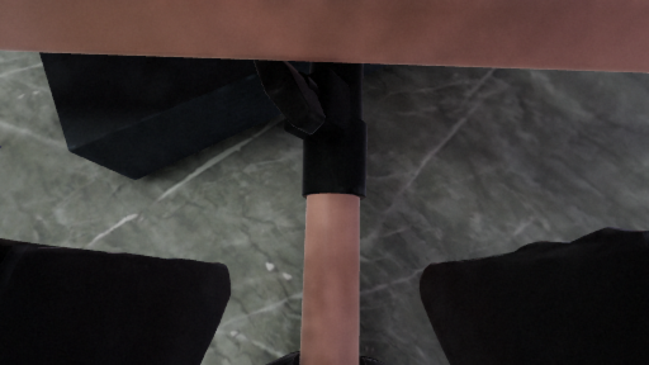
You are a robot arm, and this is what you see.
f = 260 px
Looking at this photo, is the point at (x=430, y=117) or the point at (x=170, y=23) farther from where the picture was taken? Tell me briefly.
the point at (x=430, y=117)
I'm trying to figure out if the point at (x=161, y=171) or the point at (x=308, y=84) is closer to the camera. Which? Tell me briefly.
Going with the point at (x=308, y=84).
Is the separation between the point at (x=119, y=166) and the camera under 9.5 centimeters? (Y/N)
N
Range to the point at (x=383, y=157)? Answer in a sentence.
The depth is 16.1 centimeters.
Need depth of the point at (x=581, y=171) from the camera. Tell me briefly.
Approximately 16.1 centimeters.
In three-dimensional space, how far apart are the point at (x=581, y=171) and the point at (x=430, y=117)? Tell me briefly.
9.6 centimeters
